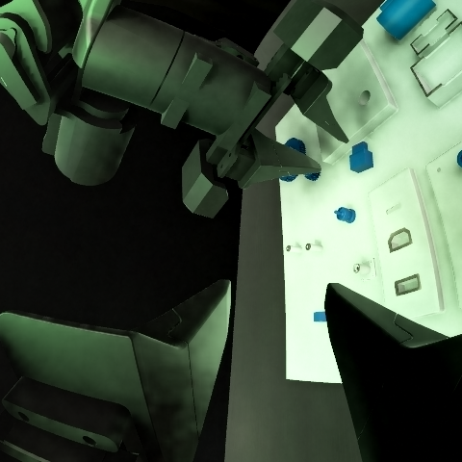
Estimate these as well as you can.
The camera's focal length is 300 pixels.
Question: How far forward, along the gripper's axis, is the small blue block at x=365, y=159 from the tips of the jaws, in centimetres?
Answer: The forward offset of the small blue block at x=365, y=159 from the gripper's fingertips along the gripper's pointing direction is 17.3 centimetres.

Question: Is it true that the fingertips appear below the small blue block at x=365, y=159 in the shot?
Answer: Yes.

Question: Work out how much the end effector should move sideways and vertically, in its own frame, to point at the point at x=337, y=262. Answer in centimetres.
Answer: To line the gripper up with the point at x=337, y=262 in its own frame, it should move 7.5 centimetres right and 5.9 centimetres down.

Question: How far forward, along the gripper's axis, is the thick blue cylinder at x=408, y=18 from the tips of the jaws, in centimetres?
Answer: The forward offset of the thick blue cylinder at x=408, y=18 from the gripper's fingertips along the gripper's pointing direction is 15.6 centimetres.

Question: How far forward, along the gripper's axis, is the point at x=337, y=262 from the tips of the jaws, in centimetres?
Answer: The forward offset of the point at x=337, y=262 from the gripper's fingertips along the gripper's pointing direction is 17.5 centimetres.

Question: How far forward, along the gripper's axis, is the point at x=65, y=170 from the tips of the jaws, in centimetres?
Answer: The forward offset of the point at x=65, y=170 from the gripper's fingertips along the gripper's pointing direction is 9.6 centimetres.

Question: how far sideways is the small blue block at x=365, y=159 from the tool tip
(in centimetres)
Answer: Measured sideways from the fingers, the position of the small blue block at x=365, y=159 is 9.4 centimetres right.

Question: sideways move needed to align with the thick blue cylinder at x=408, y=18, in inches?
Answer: Laterally, the thick blue cylinder at x=408, y=18 lies away from the gripper tips by 5.3 inches right.

